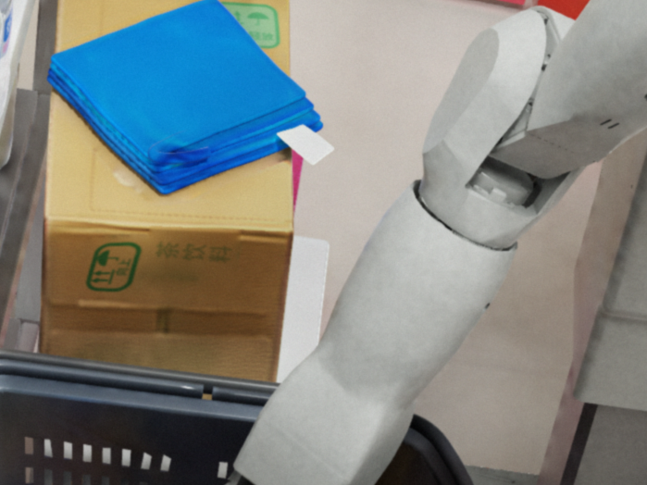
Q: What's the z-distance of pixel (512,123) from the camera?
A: 6.7 ft.
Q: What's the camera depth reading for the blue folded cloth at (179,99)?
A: 7.7 ft.
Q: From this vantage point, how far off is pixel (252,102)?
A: 7.7 ft.
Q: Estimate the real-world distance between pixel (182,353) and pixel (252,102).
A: 0.7 ft.
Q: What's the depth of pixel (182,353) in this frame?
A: 7.8 ft.
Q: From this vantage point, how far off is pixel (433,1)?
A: 12.7 ft.
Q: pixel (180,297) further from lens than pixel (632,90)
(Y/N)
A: Y.
